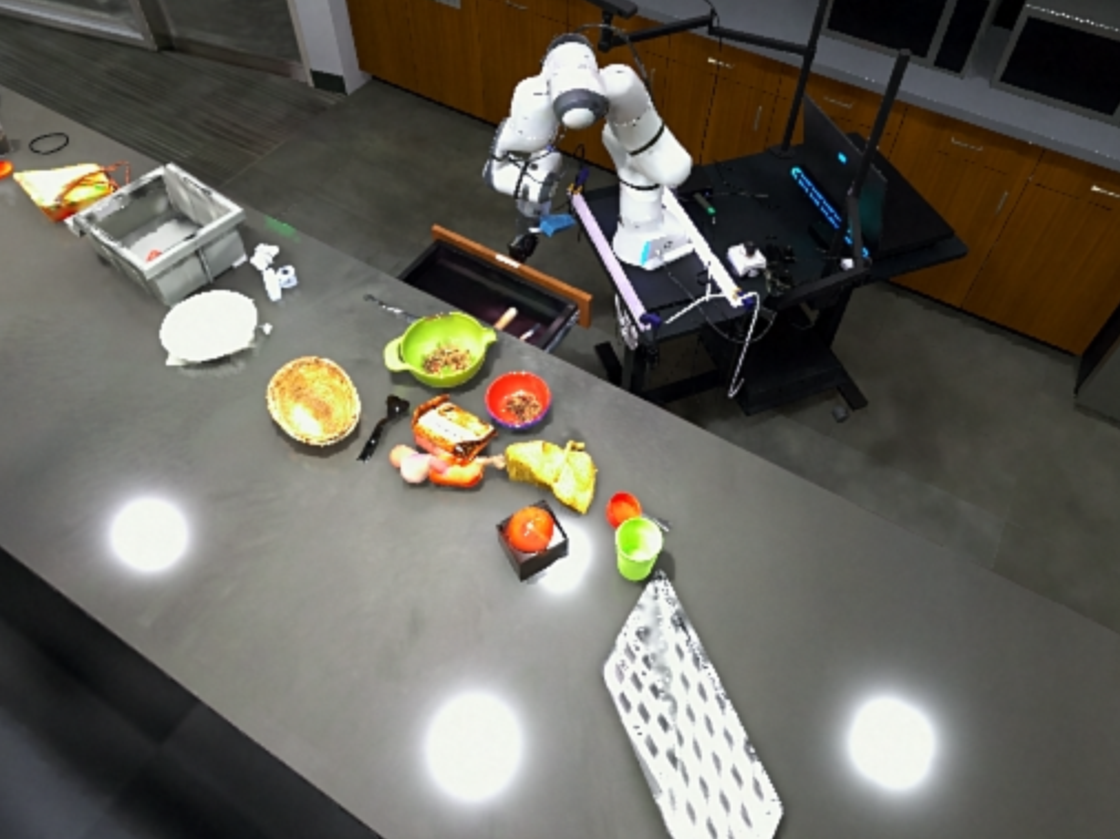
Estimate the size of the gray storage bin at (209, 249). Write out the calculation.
True span ≈ 35.7 cm
Opposite edges: (119, 188), (223, 275)
Apparent span = √((223 - 119)² + (275 - 188)²) = 136 px
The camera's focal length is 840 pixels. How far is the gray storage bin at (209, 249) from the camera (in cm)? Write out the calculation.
Distance = focal length × true span / apparent span = 840 × 35.7 / 136 = 220.5 cm
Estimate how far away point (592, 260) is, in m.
3.500
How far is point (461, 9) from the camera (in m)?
3.609
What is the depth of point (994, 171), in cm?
283.8
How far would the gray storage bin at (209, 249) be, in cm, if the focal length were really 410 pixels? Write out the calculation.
Distance = focal length × true span / apparent span = 410 × 35.7 / 136 = 107.6 cm
